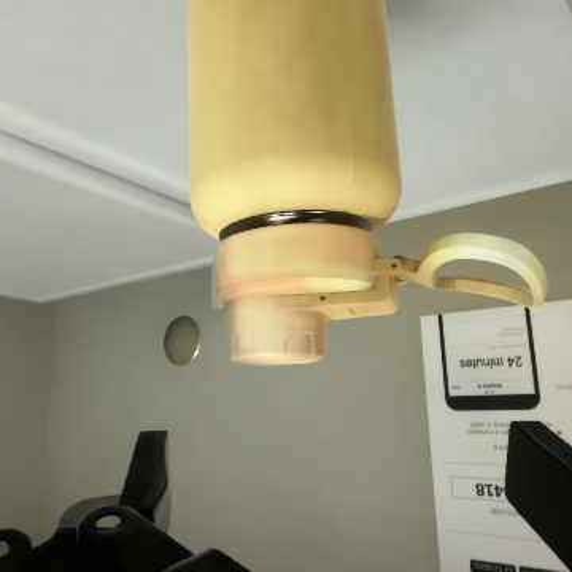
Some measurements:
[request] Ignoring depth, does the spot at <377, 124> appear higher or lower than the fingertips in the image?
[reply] The spot at <377, 124> is higher in the image.
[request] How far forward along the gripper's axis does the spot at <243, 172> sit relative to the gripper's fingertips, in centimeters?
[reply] About 7.7cm, forward only.
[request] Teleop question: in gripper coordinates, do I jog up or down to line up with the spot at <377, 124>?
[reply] Shift up.
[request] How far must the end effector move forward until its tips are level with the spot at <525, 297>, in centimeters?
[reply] About 7.7cm, forward only.
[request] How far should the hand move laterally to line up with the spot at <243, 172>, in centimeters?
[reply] That's 2.0cm left.
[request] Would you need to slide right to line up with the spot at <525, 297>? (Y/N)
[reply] Y
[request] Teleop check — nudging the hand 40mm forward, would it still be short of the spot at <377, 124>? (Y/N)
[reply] Y
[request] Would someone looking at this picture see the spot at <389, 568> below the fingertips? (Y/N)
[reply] Y.
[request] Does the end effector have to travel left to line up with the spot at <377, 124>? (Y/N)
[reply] N
